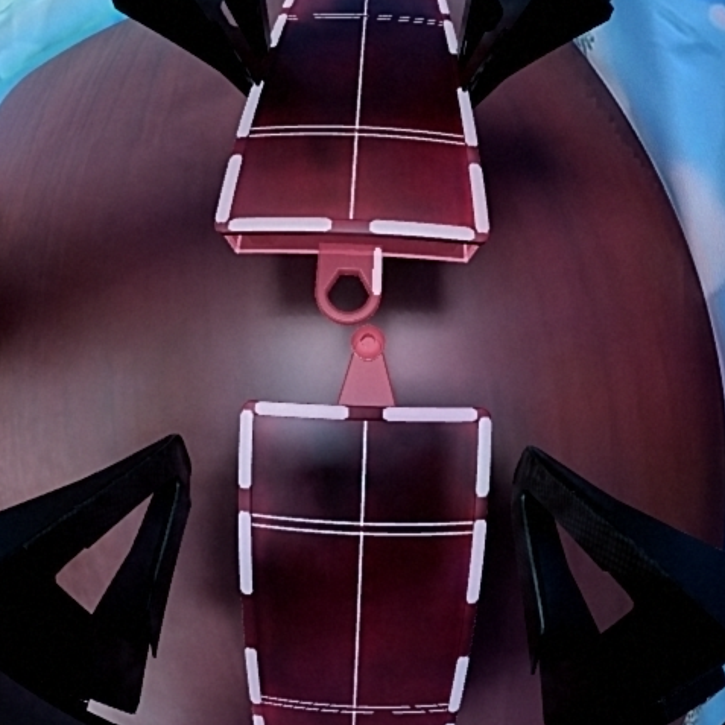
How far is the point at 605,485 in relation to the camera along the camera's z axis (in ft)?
0.472

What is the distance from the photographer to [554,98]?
0.177 m

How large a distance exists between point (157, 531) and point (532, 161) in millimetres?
232

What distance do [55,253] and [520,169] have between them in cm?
27.9

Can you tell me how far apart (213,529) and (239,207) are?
13.3cm

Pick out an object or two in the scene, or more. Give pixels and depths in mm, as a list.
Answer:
- red toy carriage (322, 626): 97 mm

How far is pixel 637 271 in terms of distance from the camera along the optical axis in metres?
0.158

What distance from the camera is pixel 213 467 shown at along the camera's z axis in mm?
149

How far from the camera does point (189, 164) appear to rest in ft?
0.564

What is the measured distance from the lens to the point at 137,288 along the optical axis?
0.530ft

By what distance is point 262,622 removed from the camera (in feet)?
0.321

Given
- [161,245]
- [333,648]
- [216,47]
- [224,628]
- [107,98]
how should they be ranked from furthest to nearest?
1. [107,98]
2. [161,245]
3. [224,628]
4. [333,648]
5. [216,47]

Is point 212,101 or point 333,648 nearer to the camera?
point 333,648

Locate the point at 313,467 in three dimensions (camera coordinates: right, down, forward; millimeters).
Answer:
(-14, 31, 105)

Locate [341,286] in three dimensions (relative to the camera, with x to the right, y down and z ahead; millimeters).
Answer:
(-9, -33, 159)

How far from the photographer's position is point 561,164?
0.168m

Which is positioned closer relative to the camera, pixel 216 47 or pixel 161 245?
pixel 216 47

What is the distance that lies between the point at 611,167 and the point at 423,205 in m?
0.173
